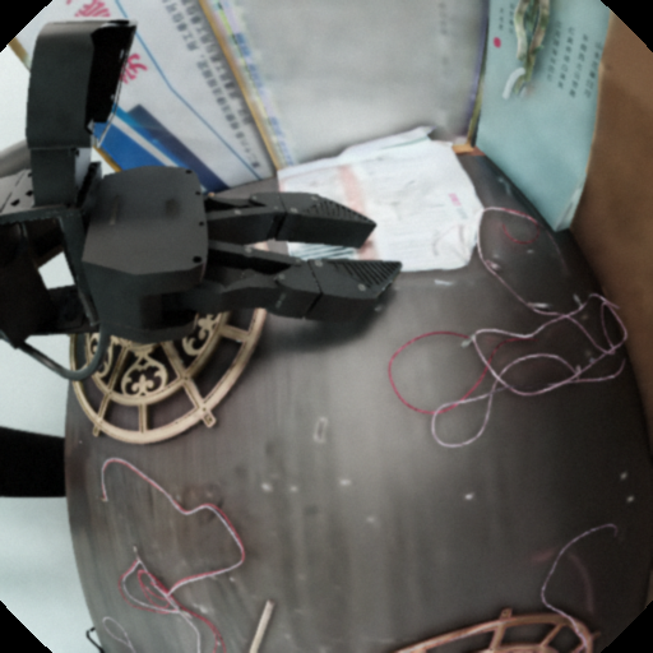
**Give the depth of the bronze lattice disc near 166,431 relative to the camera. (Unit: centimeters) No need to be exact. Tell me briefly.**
Around 20 centimeters.

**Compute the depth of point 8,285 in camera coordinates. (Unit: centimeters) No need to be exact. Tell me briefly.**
9 centimeters from the camera.

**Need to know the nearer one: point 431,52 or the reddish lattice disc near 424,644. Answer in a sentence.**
That's the reddish lattice disc near 424,644.

